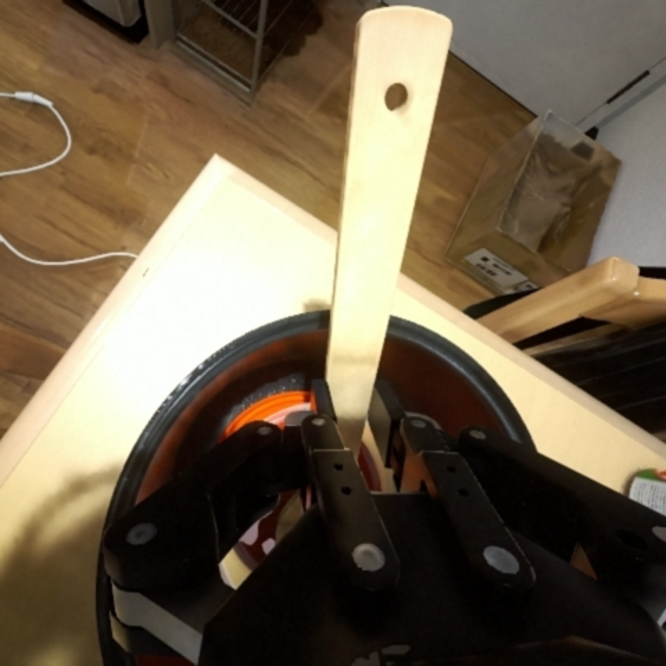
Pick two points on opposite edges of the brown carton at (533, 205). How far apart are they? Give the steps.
Real size ≈ 43.1 cm
Opposite edges: (478, 180), (595, 234)
Apparent size = sqrt((595 - 478)^2 + (234 - 180)^2) = 129 px
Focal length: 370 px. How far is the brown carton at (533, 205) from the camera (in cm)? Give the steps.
Depth = focal length * real size / apparent size = 370 * 43.1 / 129 = 123.6 cm
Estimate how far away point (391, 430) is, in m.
0.134
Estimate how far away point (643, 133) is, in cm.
124.7
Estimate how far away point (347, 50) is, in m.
1.395
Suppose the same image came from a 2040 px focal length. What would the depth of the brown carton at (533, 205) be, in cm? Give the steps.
Depth = focal length * real size / apparent size = 2040 * 43.1 / 129 = 681.6 cm
